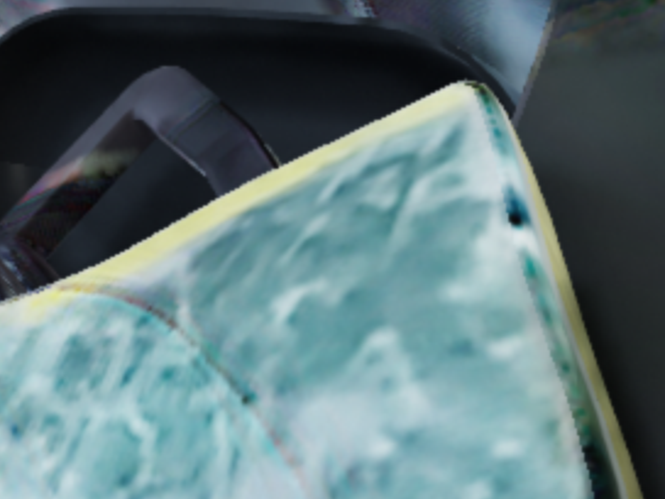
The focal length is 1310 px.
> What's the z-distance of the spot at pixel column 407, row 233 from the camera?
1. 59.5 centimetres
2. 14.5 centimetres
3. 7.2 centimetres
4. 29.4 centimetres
2
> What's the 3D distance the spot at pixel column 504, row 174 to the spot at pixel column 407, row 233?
1.3 centimetres
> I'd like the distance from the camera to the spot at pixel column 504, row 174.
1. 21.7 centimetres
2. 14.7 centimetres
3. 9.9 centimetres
2
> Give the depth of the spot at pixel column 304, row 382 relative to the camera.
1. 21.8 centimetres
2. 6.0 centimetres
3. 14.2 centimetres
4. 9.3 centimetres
3
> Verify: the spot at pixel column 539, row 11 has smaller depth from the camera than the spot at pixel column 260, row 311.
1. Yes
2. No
2
